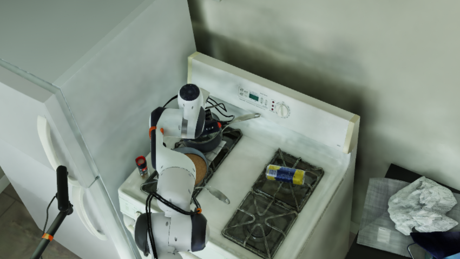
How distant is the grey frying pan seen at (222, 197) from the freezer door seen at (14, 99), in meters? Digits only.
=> 0.81
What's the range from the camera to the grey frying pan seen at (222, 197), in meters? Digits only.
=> 2.10
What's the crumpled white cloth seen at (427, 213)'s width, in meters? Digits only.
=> 0.28
